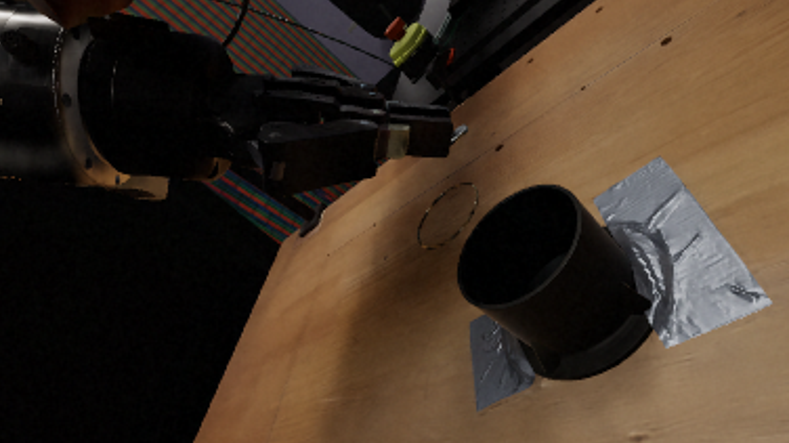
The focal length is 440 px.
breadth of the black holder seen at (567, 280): 0.07 meters
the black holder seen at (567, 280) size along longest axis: 0.11 meters
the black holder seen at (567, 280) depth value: 0.20 meters
